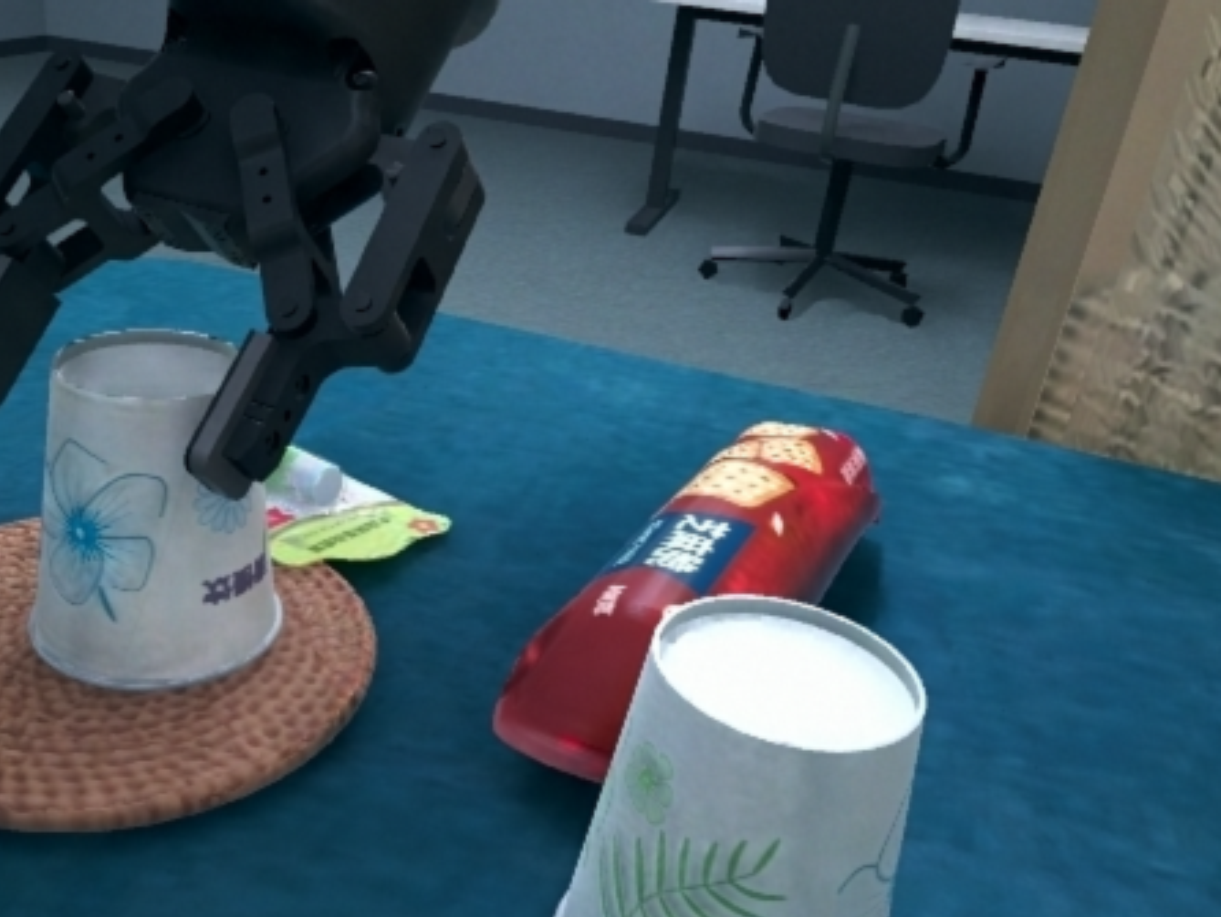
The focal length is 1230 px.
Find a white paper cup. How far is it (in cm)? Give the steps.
Location: (759, 797)
Endpoints: (605, 780), (903, 833)
Size in pixels = √((903 - 605)² + (833 - 780)²) = 303 px
Real size ≈ 5.8 cm
Depth = focal length × real size / size in pixels = 1230 × 5.8 / 303 = 23.5 cm
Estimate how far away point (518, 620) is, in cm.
40.2
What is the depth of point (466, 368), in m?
0.606
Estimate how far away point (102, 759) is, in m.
0.309
